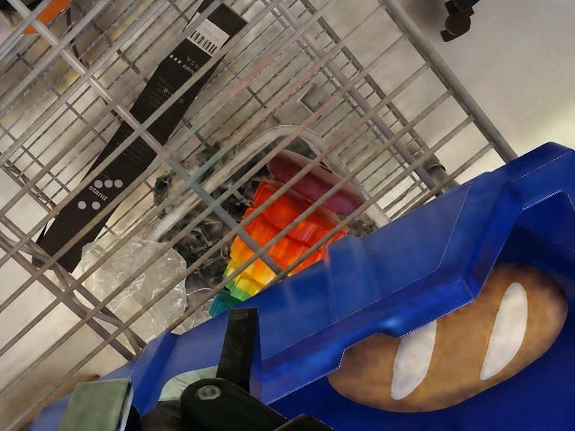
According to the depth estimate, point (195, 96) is 78.1 centimeters from the camera.
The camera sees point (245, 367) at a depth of 12.3 centimeters.
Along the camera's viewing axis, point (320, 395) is 37.4 centimeters out.
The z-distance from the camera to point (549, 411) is 29.1 centimeters.
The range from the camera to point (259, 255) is 34.8 centimeters.
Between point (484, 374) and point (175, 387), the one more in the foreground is point (175, 387).
